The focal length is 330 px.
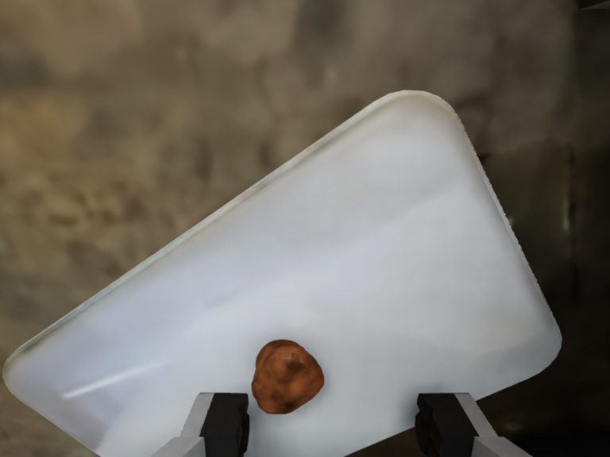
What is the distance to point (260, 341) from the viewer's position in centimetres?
12.2

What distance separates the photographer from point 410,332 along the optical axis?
0.121 metres

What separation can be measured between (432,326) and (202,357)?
87 millimetres

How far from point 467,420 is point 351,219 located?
0.064 m

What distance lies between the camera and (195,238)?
10.6 centimetres

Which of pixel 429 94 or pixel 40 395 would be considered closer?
pixel 429 94

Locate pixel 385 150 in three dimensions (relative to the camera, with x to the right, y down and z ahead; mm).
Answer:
(23, -23, 95)

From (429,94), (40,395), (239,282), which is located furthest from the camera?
(40,395)

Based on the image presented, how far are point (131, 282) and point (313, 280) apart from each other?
0.063 m

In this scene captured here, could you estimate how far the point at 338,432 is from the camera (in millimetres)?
142

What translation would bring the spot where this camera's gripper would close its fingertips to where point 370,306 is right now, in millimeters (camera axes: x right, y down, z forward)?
(15, -29, 12)

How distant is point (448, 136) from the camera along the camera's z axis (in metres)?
0.093

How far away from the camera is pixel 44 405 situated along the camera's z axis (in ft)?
0.446

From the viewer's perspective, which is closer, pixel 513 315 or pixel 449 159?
pixel 449 159

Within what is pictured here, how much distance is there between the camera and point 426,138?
0.307 feet

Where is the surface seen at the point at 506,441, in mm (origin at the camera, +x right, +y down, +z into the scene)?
(50, 53, 82)

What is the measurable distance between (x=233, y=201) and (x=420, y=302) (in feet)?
0.241

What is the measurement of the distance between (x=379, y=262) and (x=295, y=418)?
81 millimetres

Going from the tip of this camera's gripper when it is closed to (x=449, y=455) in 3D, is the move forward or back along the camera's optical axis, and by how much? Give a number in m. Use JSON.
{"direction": "back", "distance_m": 0.019}

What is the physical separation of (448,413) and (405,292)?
38 mm

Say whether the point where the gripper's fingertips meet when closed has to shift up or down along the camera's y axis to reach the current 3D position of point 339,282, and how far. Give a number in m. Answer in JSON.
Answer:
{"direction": "up", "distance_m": 0.038}

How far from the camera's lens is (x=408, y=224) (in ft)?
0.341

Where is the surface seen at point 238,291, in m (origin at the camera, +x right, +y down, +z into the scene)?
(-0.023, 0.022, 0.114)

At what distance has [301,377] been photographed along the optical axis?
4.30 inches

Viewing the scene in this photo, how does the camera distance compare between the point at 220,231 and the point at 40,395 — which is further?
the point at 40,395

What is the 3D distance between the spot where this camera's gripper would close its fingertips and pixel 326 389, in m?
0.029

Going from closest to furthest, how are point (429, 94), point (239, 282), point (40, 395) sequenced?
1. point (429, 94)
2. point (239, 282)
3. point (40, 395)
